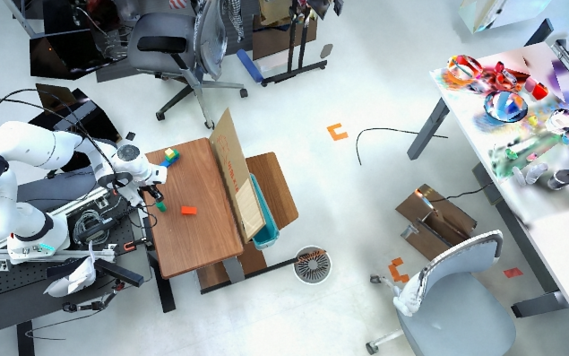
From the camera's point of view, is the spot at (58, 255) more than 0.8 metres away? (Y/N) Y
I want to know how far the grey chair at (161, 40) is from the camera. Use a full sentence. The camera sees the grey chair at (161, 40) at a depth of 2.09 metres.
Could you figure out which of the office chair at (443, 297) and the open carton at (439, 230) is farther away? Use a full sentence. In terms of distance to the camera, between the office chair at (443, 297) and the open carton at (439, 230) the larger belongs to the open carton.
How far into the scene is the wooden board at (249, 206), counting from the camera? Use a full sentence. The wooden board at (249, 206) lies at roughly 1.63 metres from the camera.
